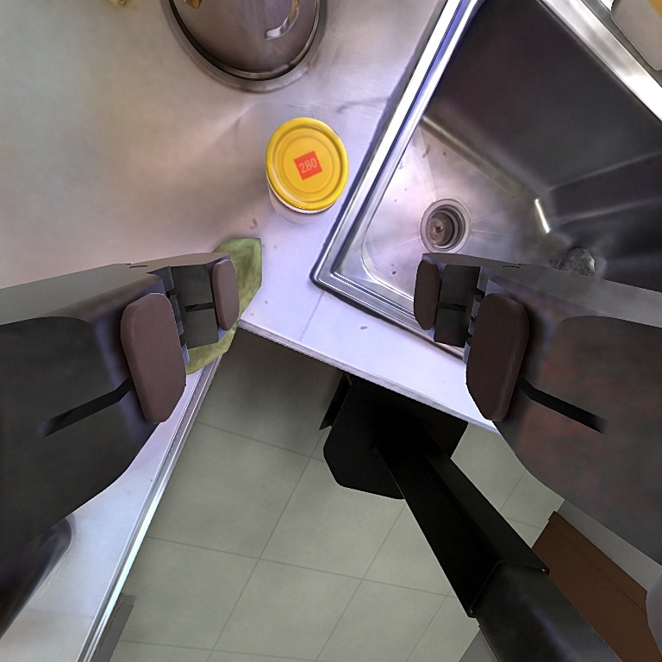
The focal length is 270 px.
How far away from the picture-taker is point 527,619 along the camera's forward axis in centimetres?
44.5

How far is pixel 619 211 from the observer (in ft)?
1.532

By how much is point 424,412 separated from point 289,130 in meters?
1.022

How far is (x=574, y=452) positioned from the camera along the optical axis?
0.162 ft

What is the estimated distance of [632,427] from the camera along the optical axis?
0.138 ft

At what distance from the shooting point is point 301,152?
0.212 m

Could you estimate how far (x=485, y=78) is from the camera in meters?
0.398

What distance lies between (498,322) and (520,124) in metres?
0.567

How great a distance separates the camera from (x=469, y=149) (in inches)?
20.52

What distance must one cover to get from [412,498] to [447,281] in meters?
0.836

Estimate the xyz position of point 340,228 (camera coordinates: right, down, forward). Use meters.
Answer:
(0.010, -0.115, 0.308)

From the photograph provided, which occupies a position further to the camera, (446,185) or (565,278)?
(446,185)

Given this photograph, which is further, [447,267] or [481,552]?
[481,552]

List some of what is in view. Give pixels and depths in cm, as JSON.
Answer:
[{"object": "sink drain", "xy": [451, 236], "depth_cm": 59.5}]

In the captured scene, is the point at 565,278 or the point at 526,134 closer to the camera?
the point at 565,278

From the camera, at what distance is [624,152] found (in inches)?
16.17

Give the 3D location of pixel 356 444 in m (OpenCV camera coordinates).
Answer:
(0.094, 0.420, 1.011)
